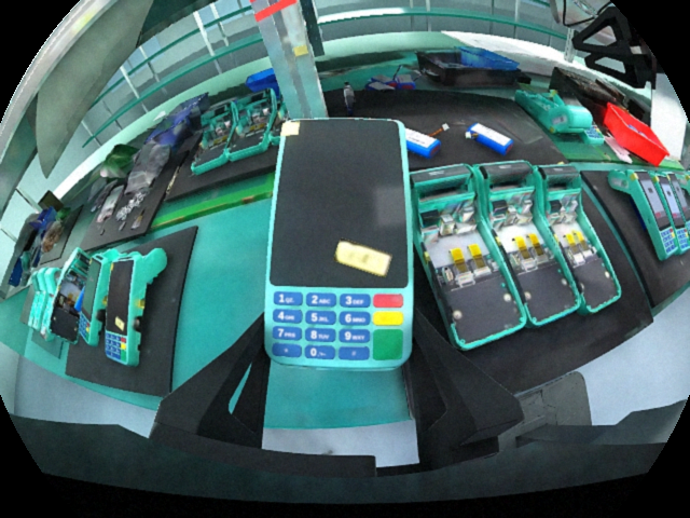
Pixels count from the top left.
**From where this photo was taken, how far away is the point at (318, 228)?**
12.7cm.

**Say how far the teal payment terminal near (353, 310) is from the black mat near (111, 233).**
57.2cm.

**How far is the open payment terminal near (467, 268) to the point at (273, 448)?**
102.4cm.

**depth check: the open payment terminal near (467, 268) beyond the teal payment terminal near (353, 310)?**
Yes.

**how far is it the point at (318, 228) to the point at (546, 207)**
25.8cm.

